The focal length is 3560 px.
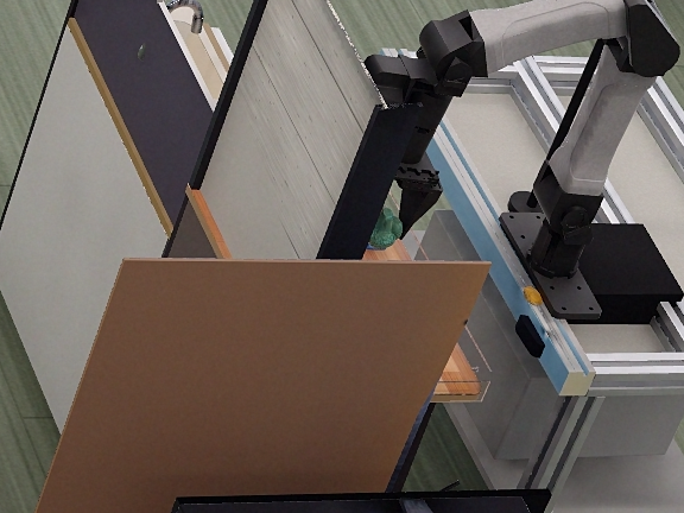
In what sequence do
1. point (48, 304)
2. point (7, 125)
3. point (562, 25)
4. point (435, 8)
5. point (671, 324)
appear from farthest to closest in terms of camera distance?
point (435, 8)
point (7, 125)
point (48, 304)
point (671, 324)
point (562, 25)

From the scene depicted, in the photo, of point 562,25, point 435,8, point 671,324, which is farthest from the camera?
point 435,8

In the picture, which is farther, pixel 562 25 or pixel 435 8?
pixel 435 8

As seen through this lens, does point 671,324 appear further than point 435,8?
No

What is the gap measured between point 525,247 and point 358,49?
130.3 cm

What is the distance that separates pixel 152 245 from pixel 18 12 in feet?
3.69

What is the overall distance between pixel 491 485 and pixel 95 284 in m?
0.59

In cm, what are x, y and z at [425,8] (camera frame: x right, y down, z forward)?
(14.1, -41.7, 599.4)

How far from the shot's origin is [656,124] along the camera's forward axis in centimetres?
500.7

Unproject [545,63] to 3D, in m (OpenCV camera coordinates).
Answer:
(0.286, -0.271, 4.999)

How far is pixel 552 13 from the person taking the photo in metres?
4.28

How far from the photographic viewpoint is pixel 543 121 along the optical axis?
4.89 metres

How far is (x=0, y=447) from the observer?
4.80m

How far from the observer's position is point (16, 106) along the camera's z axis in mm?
5416

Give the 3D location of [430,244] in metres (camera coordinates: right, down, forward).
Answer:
(0.123, -0.017, 4.945)

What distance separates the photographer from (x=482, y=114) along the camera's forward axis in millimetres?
4911

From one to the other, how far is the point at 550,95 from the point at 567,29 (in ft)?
2.10

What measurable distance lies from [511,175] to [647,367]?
43.3cm

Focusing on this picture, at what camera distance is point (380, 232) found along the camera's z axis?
14.379ft

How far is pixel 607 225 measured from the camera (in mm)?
4696

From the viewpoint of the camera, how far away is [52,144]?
489.0cm

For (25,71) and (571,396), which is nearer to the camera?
(571,396)

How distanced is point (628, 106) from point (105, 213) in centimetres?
75.3
